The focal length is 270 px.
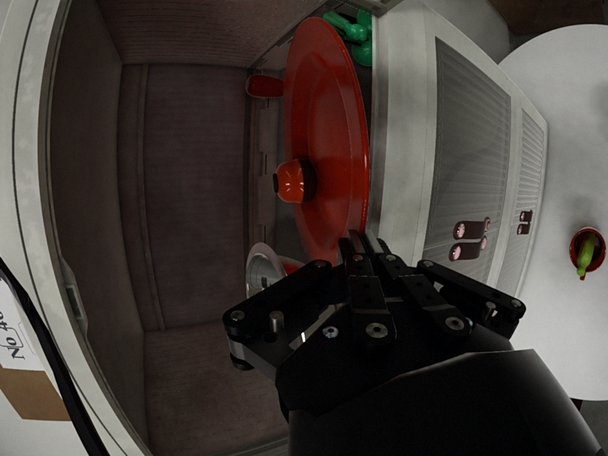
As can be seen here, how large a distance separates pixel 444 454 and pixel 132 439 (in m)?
0.23

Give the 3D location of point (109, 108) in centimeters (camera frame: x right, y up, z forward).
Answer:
(-24.5, 15.1, 25.2)

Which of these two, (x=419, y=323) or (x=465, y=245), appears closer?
(x=419, y=323)

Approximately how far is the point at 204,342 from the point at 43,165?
15.27 inches

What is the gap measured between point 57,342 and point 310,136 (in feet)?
1.02

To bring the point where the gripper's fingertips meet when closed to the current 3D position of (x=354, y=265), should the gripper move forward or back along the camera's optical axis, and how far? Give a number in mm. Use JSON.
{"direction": "back", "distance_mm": 51}

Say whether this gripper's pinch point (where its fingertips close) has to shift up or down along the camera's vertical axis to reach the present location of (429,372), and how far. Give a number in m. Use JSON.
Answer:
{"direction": "down", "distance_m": 0.016}

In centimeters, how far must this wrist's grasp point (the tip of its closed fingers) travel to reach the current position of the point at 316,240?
12.4

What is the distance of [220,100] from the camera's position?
37.1 centimetres

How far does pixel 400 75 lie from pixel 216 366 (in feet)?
1.37

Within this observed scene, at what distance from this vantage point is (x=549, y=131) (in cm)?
40.9

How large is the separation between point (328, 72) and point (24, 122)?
229 mm

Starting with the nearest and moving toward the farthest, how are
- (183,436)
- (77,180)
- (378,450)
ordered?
(378,450)
(77,180)
(183,436)

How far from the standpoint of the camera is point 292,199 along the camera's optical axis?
302mm

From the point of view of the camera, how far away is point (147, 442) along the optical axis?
197 mm

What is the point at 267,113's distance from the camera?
0.40 metres

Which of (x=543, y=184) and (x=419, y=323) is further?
(x=543, y=184)

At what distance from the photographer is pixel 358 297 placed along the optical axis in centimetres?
9.1

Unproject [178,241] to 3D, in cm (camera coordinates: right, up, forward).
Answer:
(-20.0, -2.2, 39.7)

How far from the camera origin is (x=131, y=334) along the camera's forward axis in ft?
0.99

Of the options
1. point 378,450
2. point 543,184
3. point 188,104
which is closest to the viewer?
point 378,450

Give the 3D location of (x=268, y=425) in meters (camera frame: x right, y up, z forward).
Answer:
(-0.043, -0.236, 0.258)

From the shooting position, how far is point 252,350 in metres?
0.08

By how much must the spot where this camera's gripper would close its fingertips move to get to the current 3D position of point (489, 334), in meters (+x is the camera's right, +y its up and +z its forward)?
(0.031, -0.028, -0.098)

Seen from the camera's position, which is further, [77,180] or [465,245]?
[465,245]

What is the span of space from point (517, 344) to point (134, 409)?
0.83 m

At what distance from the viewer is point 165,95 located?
32.9 cm
